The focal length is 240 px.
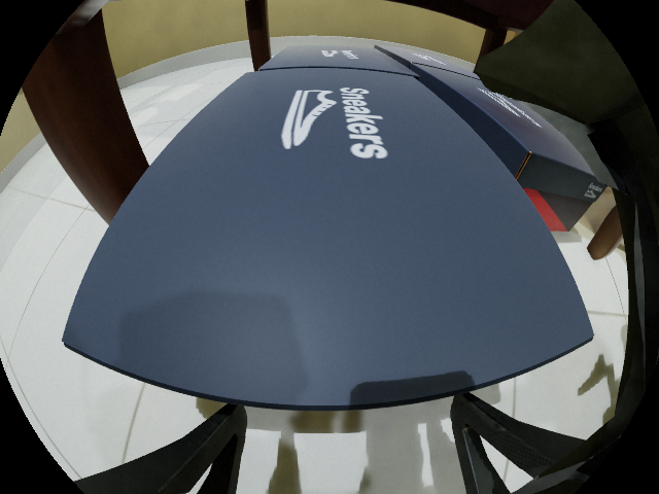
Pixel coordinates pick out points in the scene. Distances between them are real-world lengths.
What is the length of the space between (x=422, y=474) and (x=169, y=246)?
7.93 inches

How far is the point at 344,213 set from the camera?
84 millimetres

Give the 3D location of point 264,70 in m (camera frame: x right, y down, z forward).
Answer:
(-0.083, -0.225, 0.240)

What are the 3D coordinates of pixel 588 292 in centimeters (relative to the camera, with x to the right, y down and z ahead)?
(35.2, 6.2, 18.3)

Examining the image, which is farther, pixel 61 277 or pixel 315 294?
pixel 61 277

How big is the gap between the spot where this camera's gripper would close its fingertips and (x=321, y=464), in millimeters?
79

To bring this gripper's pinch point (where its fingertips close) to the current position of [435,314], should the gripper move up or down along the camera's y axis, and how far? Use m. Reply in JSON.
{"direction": "up", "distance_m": 0.051}

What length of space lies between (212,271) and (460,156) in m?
0.135

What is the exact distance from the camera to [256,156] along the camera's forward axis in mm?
106

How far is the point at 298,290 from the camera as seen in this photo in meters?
0.066

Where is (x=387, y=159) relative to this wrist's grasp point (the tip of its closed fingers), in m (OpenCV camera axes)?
(0.018, -0.112, 0.025)

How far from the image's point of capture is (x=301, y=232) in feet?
0.258

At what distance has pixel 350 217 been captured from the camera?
0.083 metres

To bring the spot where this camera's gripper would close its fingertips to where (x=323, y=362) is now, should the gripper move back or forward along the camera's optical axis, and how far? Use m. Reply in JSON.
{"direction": "back", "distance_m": 0.029}

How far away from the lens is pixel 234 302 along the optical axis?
0.063 meters

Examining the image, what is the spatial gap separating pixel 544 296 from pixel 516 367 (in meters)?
0.034

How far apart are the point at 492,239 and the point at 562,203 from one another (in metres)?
0.262

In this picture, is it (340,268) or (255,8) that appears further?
(255,8)

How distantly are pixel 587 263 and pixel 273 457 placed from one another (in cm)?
45.7

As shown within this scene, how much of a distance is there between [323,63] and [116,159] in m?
0.278

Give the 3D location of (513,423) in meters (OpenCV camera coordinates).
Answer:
(0.062, 0.060, 0.048)

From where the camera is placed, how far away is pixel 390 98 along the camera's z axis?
170 mm

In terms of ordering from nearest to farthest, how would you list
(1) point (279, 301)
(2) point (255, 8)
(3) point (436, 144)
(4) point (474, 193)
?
1. (1) point (279, 301)
2. (4) point (474, 193)
3. (3) point (436, 144)
4. (2) point (255, 8)

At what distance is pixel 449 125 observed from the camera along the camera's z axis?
0.145 m

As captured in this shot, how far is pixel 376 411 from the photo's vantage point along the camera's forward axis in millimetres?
135

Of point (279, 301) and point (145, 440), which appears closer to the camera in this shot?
point (279, 301)

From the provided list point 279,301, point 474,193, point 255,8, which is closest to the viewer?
point 279,301
